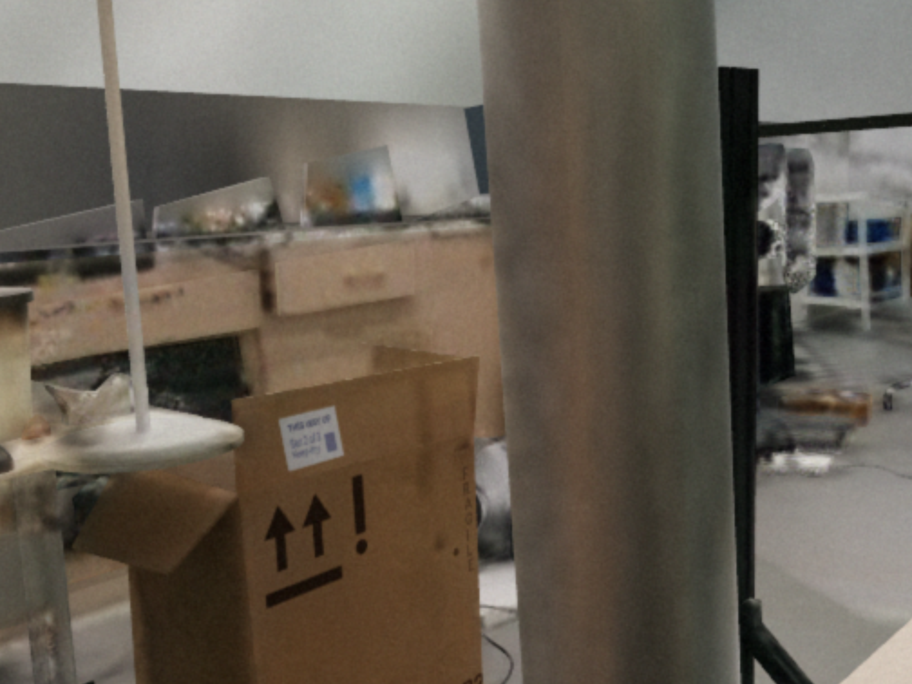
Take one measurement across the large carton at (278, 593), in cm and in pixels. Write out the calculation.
Real span ≈ 68.5 cm
Opposite edges: (135, 679), (475, 478)
Apparent span = √((475 - 135)² + (679 - 478)²) = 395 px
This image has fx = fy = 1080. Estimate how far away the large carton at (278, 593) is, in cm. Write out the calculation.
Depth = focal length · real span / apparent span = 1080 · 68.5 / 395 = 187.3 cm
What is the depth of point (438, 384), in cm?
195.5
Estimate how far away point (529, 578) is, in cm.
8.4
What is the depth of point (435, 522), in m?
1.95
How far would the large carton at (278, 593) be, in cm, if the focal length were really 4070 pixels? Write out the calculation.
Depth = focal length · real span / apparent span = 4070 · 68.5 / 395 = 705.8 cm
